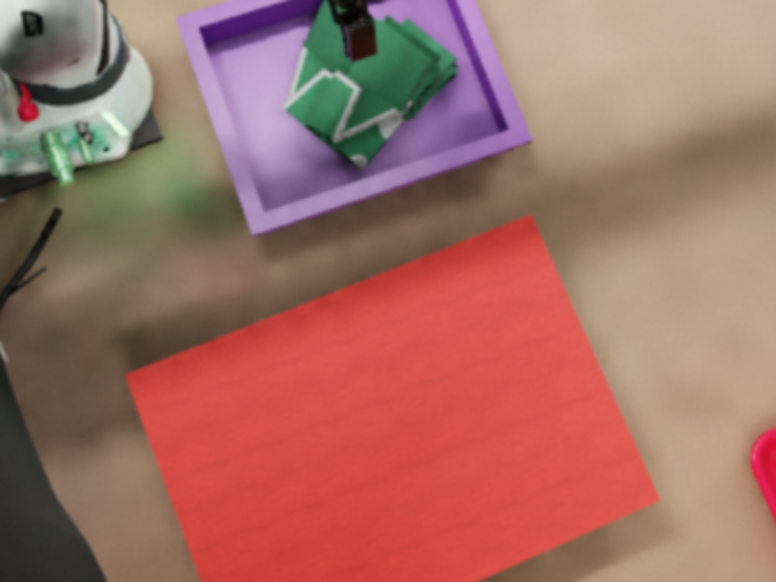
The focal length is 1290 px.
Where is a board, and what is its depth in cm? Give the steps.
Location: (447, 381)
Opposite edges: (182, 531), (591, 349)
Apparent size = √((591 - 182)² + (531 - 349)²) = 448 px
Real size ≈ 49.5 cm
Depth = focal length × real size / apparent size = 1290 × 49.5 / 448 = 142.5 cm
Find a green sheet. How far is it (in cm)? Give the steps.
Location: (359, 102)
Opposite edges: (308, 33), (412, 118)
Apparent size = √((412 - 308)² + (118 - 33)²) = 134 px
Real size ≈ 16.8 cm
Depth = focal length × real size / apparent size = 1290 × 16.8 / 134 = 161.7 cm
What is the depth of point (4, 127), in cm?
148.3
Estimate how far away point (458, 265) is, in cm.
149.4
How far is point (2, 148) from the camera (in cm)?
151.1
